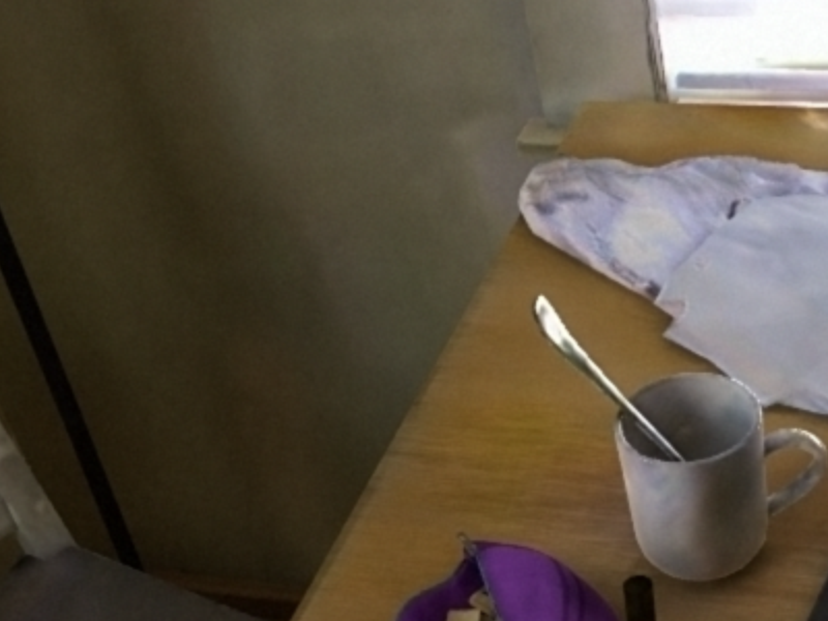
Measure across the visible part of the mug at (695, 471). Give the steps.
Actual size ≈ 10.9 cm
Edge pixels: (637, 539), (757, 400)
Apparent size = sqrt((757 - 637)^2 + (539 - 400)^2) = 184 px
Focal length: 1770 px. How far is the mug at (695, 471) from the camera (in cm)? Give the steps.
Depth = focal length * actual size / apparent size = 1770 * 10.9 / 184 = 104.9 cm
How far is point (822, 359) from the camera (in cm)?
115.8
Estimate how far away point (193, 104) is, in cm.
167.2
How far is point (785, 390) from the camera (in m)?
1.152
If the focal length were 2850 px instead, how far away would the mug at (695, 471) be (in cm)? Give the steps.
Depth = focal length * actual size / apparent size = 2850 * 10.9 / 184 = 168.8 cm
